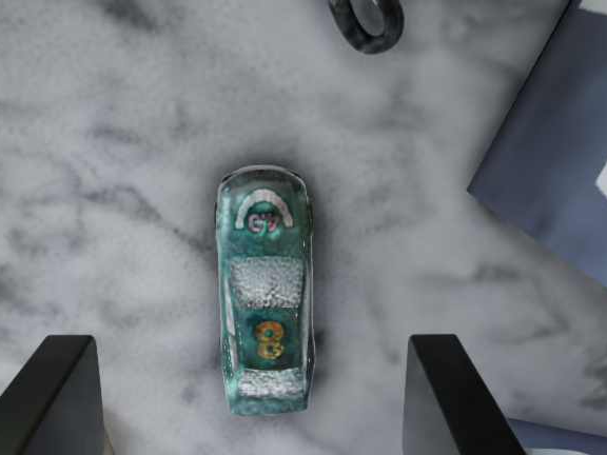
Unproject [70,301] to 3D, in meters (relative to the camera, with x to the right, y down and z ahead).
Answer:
(-0.065, 0.021, 0.183)

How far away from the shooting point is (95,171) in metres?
0.174

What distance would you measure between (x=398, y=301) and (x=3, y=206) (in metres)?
0.113

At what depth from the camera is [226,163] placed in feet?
0.585

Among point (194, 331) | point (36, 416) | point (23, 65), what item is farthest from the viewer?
point (194, 331)

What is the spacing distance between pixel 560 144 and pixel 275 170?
2.68 inches

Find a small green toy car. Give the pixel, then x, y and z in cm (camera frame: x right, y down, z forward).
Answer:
[255, 308], at (-1.2, 2.1, 16.9)

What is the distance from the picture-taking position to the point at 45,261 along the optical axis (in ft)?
0.589

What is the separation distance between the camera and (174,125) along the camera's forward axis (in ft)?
0.570

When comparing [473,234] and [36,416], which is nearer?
[36,416]

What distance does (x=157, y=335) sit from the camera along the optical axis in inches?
7.46

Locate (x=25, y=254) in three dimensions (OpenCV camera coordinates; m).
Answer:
(-0.075, 0.007, 0.178)

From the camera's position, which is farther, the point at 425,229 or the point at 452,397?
the point at 425,229

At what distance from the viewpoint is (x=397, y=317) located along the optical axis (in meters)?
0.197

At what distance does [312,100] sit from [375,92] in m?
0.017

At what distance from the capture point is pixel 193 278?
0.186 m

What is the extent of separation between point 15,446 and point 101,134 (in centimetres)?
11.3

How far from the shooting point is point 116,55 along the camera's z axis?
6.57 inches
